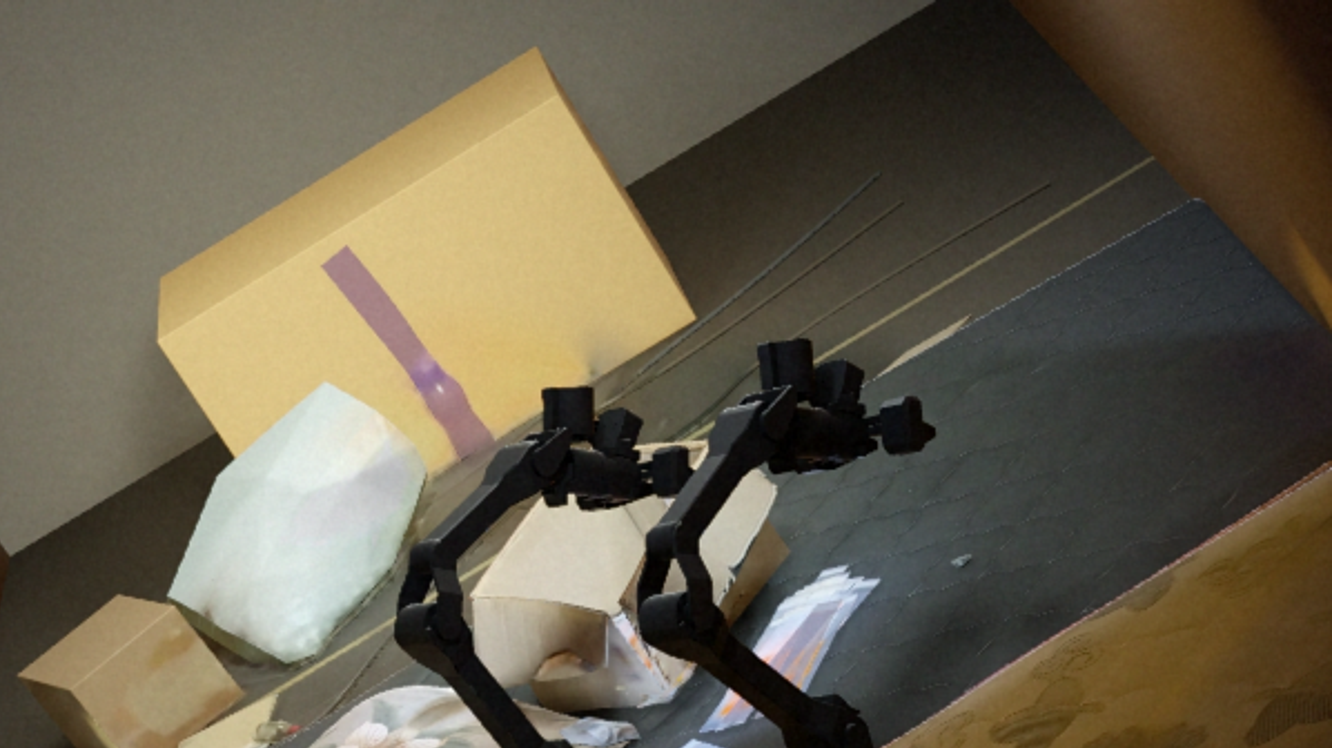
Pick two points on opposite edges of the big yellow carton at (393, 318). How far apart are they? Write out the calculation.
Real size ≈ 80.2 cm
Opposite edges: (216, 428), (619, 180)
Size in the image = √((619 − 216)² + (428 − 180)²) = 473 px
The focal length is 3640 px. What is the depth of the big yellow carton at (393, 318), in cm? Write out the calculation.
Depth = focal length × real size / size in the image = 3640 × 80.2 / 473 = 617.2 cm
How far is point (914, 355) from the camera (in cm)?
541.1
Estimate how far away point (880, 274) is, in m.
5.873
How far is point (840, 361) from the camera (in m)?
4.124
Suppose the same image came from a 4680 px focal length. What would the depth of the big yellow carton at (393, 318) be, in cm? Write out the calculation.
Depth = focal length × real size / size in the image = 4680 × 80.2 / 473 = 793.5 cm
